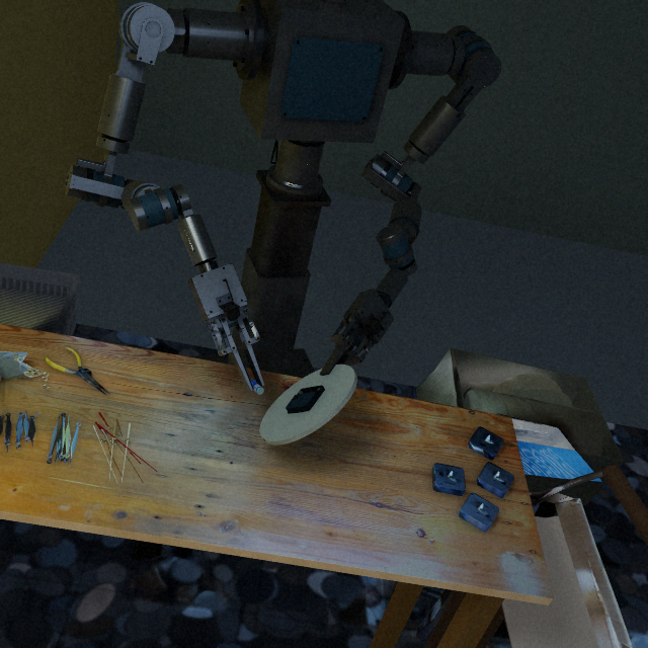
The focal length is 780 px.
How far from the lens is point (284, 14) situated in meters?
1.51

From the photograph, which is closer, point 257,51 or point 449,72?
point 257,51

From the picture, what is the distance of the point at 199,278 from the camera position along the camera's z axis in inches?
55.16

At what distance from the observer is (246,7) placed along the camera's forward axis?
5.122 feet

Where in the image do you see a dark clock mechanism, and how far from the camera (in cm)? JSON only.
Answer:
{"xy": [493, 474], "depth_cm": 153.7}

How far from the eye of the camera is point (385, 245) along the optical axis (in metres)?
1.65

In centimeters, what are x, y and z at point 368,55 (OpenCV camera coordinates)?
(9.2, -55.9, 162.4)

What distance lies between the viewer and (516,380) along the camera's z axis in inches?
81.79

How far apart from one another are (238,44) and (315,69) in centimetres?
16.3

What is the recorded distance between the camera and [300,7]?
153.0 centimetres

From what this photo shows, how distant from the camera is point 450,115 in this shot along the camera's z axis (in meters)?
1.80

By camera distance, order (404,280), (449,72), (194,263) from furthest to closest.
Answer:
1. (449,72)
2. (404,280)
3. (194,263)

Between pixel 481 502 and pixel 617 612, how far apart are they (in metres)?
0.46

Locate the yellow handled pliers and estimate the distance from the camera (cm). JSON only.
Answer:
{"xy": [83, 372], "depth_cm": 153.8}

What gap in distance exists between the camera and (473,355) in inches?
82.63

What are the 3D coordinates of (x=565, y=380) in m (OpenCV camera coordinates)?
(0.655, 0.152, 2.118)

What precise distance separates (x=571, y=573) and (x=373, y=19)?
1.26 meters

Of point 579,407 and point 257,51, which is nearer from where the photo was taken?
point 257,51

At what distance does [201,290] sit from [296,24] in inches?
22.40
